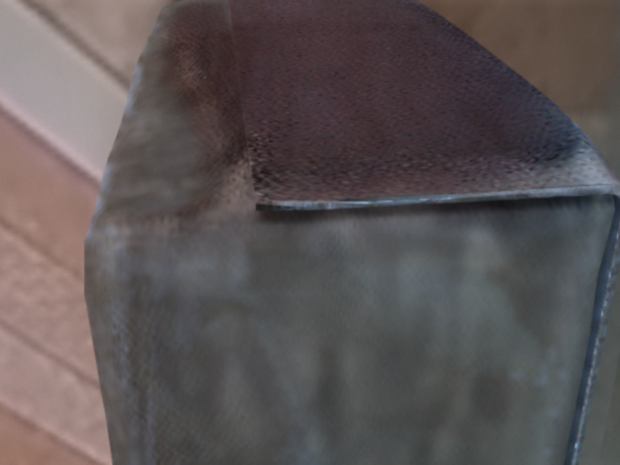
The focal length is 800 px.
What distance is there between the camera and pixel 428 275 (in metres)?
0.068

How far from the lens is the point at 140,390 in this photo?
72 mm

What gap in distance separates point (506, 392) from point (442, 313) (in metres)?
0.011

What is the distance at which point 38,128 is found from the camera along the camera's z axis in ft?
0.523

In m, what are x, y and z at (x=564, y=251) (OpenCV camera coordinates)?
(0.022, 0.002, 0.069)

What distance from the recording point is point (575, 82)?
169mm

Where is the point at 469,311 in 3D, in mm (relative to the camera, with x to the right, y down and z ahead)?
(14, 7, 70)

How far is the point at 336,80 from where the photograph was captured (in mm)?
91

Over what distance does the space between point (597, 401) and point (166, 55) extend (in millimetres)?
153

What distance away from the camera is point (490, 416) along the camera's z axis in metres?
0.076

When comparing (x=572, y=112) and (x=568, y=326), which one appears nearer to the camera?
(x=568, y=326)

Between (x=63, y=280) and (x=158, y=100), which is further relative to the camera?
(x=63, y=280)

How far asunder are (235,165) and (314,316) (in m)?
0.016

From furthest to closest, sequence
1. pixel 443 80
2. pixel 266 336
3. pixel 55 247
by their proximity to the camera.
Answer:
pixel 55 247 → pixel 443 80 → pixel 266 336

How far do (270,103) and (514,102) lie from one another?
0.082 feet

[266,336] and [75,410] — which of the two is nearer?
[266,336]

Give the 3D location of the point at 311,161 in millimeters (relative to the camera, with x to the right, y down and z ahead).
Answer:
(0, -6, 73)

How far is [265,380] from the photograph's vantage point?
71mm

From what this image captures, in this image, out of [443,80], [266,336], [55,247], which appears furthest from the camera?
[55,247]

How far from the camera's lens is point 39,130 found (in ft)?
0.524

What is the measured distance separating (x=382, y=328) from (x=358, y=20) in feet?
0.195

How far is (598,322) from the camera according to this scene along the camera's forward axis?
0.072 m
